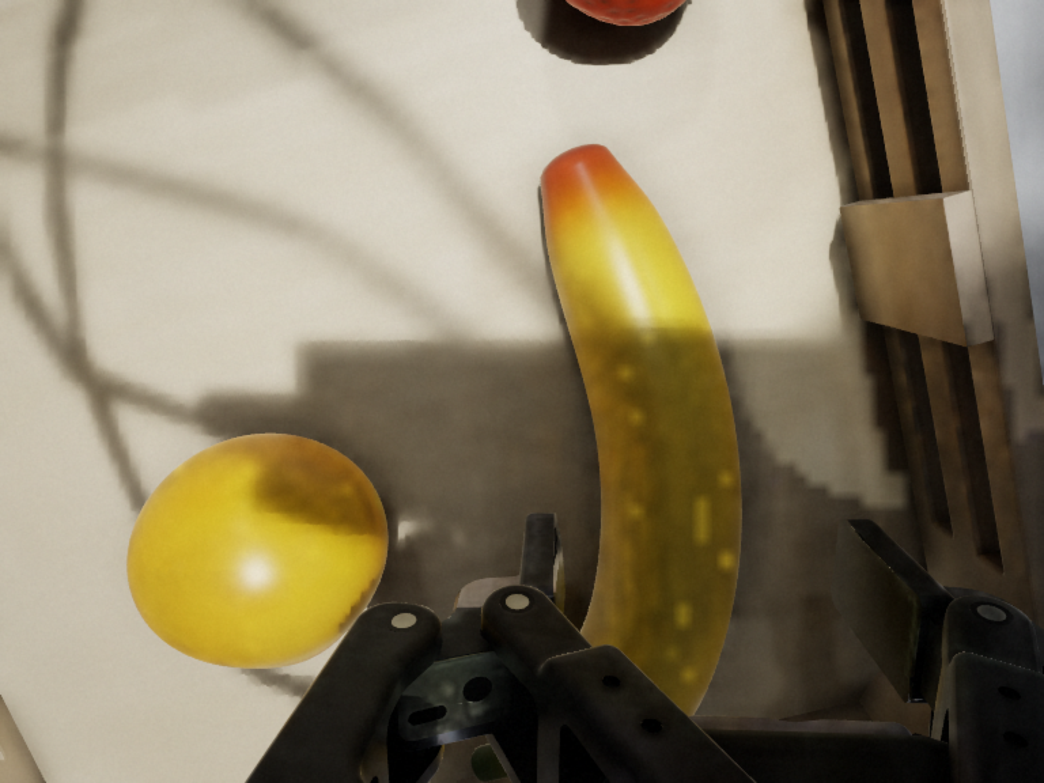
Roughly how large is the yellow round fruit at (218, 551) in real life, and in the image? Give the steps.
True size ~ 5.8 cm
Opposite edges: (127, 551), (387, 551)
Size in the image = 387 - 127 = 260 px
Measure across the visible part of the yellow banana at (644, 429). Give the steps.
True size ~ 3.4 cm
Opposite edges: (595, 434), (734, 421)
Size in the image = sqrt((734 - 595)**2 + (434 - 421)**2) = 140 px
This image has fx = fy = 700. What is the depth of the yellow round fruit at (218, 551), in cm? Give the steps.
Distance from the camera = focal length * true size / size in the image = 700 * 5.8 / 260 = 15.6 cm
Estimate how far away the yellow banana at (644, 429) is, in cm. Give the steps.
Distance from the camera = focal length * true size / size in the image = 700 * 3.4 / 140 = 17.0 cm
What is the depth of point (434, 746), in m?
0.12
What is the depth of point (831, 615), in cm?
20.8
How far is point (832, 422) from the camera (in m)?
0.20
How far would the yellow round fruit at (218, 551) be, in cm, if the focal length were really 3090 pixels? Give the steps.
Distance from the camera = focal length * true size / size in the image = 3090 * 5.8 / 260 = 68.9 cm
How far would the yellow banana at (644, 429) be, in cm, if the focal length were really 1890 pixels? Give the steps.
Distance from the camera = focal length * true size / size in the image = 1890 * 3.4 / 140 = 45.9 cm
